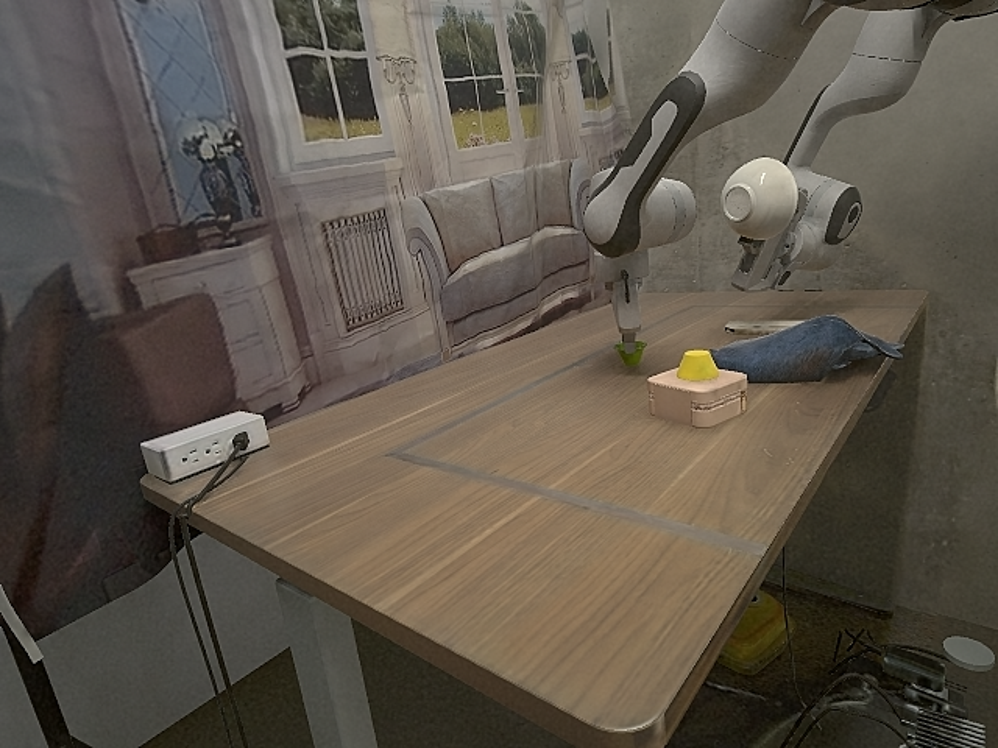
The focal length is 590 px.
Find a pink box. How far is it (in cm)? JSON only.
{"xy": [685, 398], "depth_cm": 73.8}
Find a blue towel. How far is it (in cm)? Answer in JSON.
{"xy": [796, 354], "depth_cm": 83.9}
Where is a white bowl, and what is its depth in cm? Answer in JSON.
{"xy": [771, 209], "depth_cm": 99.3}
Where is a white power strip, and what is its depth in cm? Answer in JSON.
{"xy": [175, 458], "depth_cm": 75.7}
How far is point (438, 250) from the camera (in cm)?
118.5
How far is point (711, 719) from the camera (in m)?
1.34
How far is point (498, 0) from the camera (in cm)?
121.5
